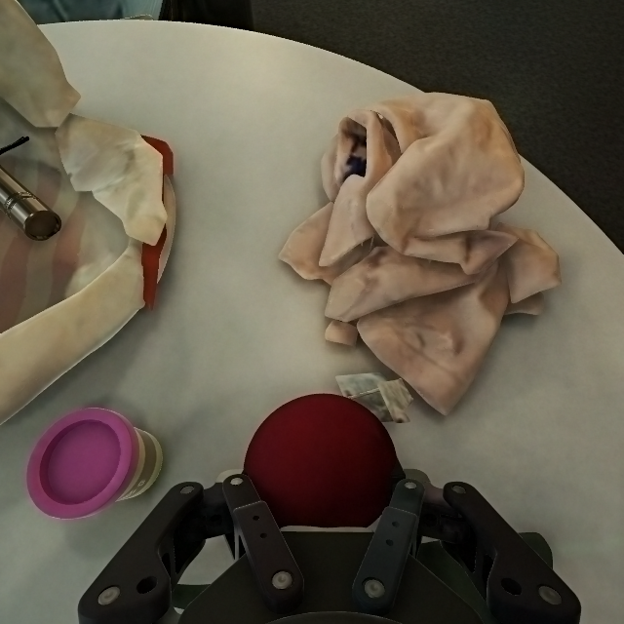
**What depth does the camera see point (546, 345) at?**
approx. 25.4 cm

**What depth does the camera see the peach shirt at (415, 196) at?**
approx. 23.3 cm

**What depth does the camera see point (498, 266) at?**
approx. 24.8 cm

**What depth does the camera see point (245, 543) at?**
approx. 11.9 cm

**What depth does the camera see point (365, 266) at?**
approx. 25.4 cm

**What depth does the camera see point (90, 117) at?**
approx. 35.4 cm

